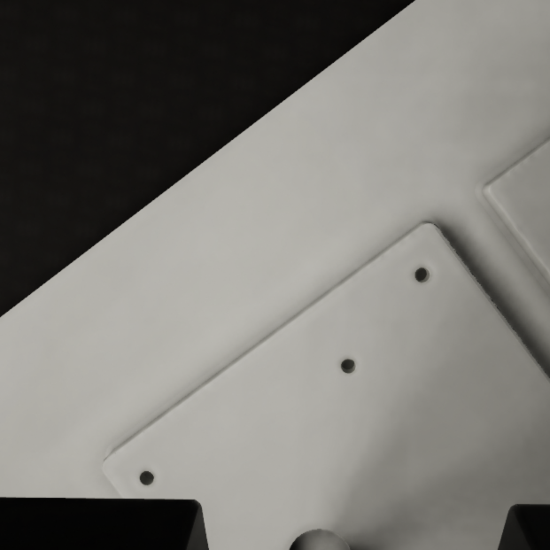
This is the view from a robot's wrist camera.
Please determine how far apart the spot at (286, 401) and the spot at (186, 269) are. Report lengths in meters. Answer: That's roughly 0.045 meters.
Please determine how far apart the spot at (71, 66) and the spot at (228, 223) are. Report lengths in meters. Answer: That's roughly 0.062 meters.
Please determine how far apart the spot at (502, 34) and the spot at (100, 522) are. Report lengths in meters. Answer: That's roughly 0.161 meters.
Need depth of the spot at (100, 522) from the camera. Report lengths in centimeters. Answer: About 4.8 centimeters.
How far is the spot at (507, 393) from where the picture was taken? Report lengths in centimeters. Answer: Somewhere near 16.7 centimeters.
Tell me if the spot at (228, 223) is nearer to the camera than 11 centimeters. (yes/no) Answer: no
